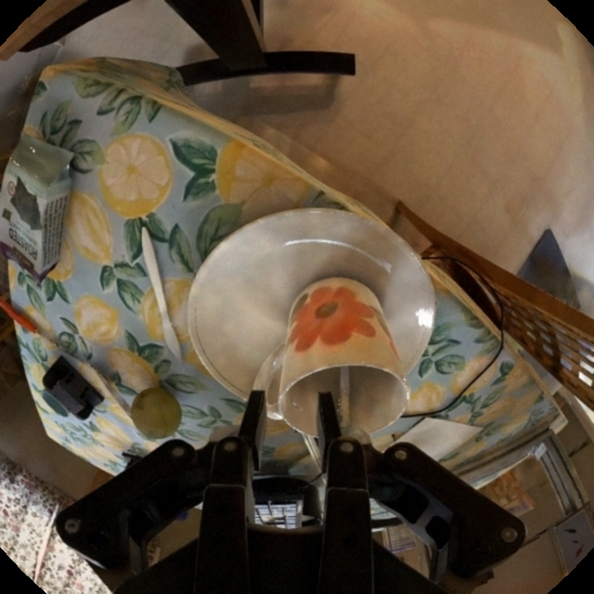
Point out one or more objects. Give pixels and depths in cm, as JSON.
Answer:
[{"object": "chair", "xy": [585, 327], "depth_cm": 20.3}, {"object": "knife", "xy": [148, 256], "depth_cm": 21.4}, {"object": "packet", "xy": [43, 225], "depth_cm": 15.9}, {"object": "green fruit", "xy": [161, 417], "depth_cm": 25.9}]

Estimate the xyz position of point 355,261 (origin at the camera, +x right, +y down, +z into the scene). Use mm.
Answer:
(47, -29, 210)

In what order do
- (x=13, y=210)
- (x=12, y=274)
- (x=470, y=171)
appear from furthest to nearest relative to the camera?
(x=470, y=171) > (x=12, y=274) > (x=13, y=210)

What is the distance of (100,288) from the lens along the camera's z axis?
0.765 ft

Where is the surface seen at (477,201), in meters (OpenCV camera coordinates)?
(0.747, -0.394, 0.884)

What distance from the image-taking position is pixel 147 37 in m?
0.550

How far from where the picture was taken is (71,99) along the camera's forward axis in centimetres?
13.4

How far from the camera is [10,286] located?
0.230 meters

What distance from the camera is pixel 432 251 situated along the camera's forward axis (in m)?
0.599

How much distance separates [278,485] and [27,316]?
0.508 m

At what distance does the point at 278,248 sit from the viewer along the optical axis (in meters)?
0.203

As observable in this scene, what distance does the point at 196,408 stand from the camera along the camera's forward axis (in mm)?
325

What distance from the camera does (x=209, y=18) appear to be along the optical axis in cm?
25.9

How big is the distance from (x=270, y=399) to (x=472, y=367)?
0.261 metres

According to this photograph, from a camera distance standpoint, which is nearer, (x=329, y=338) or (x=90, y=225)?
(x=329, y=338)

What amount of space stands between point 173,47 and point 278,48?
15.58 inches

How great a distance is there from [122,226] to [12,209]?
0.137 m

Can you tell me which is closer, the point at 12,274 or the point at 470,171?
the point at 12,274
